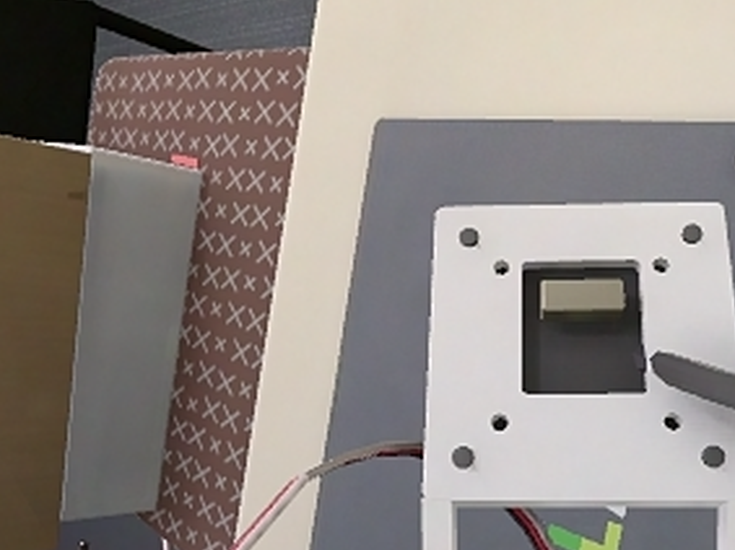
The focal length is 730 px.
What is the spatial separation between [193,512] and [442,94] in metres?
0.589

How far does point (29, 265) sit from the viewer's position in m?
0.773

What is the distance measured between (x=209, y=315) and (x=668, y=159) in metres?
0.613

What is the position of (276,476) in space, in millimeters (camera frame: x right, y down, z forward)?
(-61, 144, 532)

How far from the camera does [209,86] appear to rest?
35.18 inches

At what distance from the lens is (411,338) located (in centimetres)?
44.7

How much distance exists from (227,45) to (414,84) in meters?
1.609

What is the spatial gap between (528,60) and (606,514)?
0.251 metres

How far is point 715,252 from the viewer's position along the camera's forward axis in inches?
4.02

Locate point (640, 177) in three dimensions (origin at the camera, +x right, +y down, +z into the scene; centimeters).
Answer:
(13.6, -4.9, 34.7)

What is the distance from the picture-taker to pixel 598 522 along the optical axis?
0.343 m

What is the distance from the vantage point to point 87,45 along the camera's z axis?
3.668ft

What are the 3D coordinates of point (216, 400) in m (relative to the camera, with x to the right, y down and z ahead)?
(-0.156, 0.139, 0.830)

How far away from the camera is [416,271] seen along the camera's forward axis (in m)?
0.449

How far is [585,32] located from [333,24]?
0.676 feet

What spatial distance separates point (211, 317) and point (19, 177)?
0.723 feet

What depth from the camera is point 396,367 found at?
17.86 inches

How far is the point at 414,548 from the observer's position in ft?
1.407

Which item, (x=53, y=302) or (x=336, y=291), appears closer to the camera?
(x=336, y=291)
